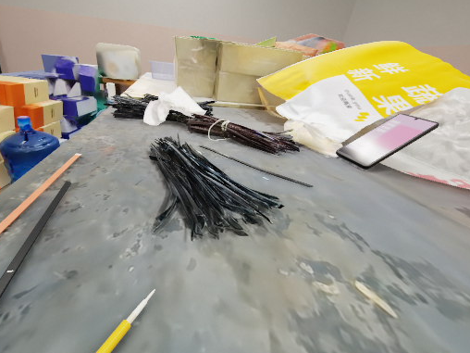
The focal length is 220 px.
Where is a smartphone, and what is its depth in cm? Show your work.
Position in the image: (402, 131)
Endpoints: (349, 161), (422, 118)
Size in pixels = √((422 − 349)² + (161 − 118)²) = 85 px
Physical size ≈ 16.7 cm
Depth = focal length × physical size / size in pixels = 220 × 16.7 / 85 = 43.2 cm
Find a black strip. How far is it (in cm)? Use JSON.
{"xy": [7, 274], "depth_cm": 15.1}
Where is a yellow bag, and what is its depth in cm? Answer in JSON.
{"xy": [375, 94], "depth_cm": 56.5}
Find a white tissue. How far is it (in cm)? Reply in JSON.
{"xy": [160, 111], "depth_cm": 53.1}
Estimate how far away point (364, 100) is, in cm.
56.3
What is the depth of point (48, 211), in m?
0.213
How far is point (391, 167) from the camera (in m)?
0.422
